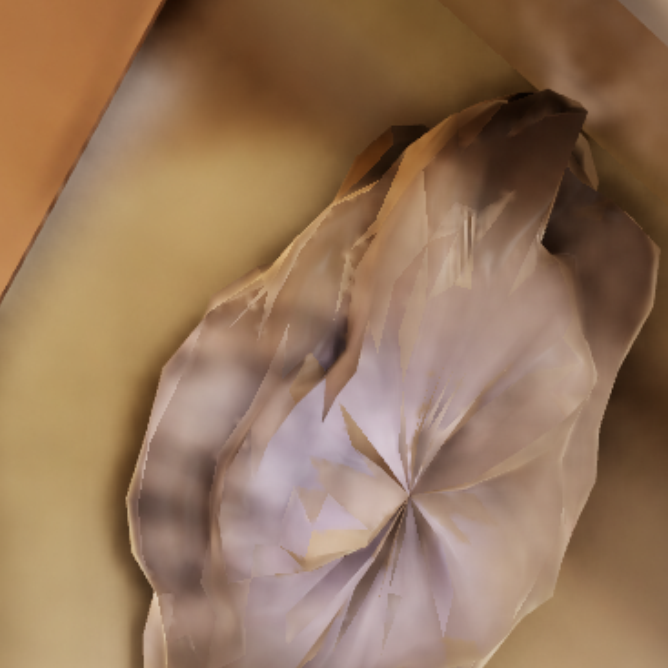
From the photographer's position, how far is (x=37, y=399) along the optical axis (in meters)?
0.18

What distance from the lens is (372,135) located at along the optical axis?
0.596 feet

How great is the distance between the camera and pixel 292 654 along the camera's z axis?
0.16m

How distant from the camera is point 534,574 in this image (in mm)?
167

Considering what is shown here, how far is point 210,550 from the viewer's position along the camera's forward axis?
0.555 ft

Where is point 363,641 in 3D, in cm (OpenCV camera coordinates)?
(0.3, 3.6, 16.5)

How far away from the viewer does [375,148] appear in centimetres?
18.0

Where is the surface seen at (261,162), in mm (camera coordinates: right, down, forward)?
(-9, -22, 181)

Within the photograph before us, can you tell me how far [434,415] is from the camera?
16.1 cm

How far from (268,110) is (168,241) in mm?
21

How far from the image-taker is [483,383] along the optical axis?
159 mm

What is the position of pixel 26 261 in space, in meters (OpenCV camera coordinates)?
(-0.039, -0.009, 0.180)

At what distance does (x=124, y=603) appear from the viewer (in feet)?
0.63
